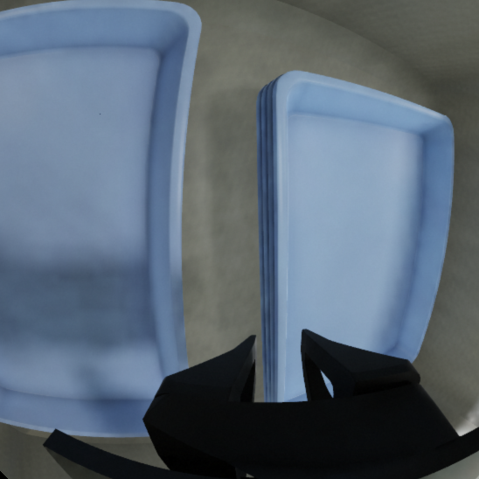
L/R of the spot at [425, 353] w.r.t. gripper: Right.
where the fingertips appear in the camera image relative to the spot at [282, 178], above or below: Below.
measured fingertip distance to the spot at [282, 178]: 3.4 inches.
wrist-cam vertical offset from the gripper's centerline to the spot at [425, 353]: Down: 4.9 inches.
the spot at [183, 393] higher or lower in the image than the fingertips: Lower.
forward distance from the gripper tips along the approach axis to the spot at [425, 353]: 4.6 inches.
